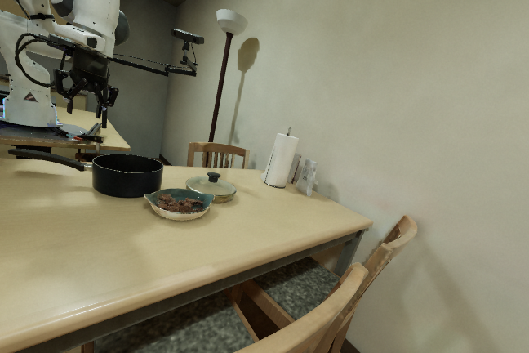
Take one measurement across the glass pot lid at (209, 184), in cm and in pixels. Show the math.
Real span ~ 18.3 cm
Endpoints: (195, 177), (233, 198)
Apparent span = sqrt((233 - 195)**2 + (198 - 177)**2) = 43 px
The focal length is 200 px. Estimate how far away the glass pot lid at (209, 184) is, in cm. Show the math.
Depth = focal length * real span / apparent span = 200 * 18.3 / 43 = 85.1 cm
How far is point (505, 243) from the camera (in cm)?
69.7
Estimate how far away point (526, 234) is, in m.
0.67
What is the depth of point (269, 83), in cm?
157.9
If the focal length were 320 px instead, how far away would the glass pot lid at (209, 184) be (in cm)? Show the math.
Depth = focal length * real span / apparent span = 320 * 18.3 / 43 = 136.2 cm
